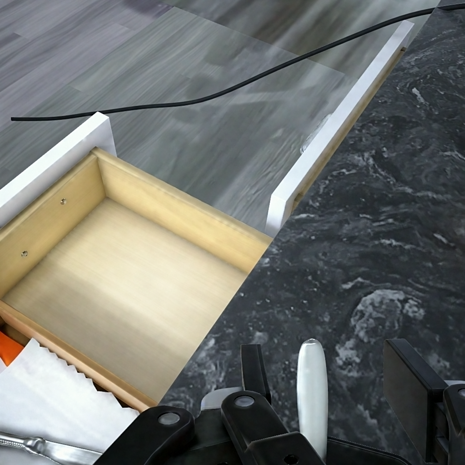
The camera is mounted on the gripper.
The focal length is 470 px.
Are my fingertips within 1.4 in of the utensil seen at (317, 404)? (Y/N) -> N
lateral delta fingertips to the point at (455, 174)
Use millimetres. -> 199 mm to the right to line up with the point at (455, 174).
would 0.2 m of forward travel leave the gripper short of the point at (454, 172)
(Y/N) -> Y
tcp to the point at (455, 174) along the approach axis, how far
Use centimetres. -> Looks like 33.0 cm.
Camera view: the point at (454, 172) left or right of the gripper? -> Right, that's it.
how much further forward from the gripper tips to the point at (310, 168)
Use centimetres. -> Around 39.6 cm to go.
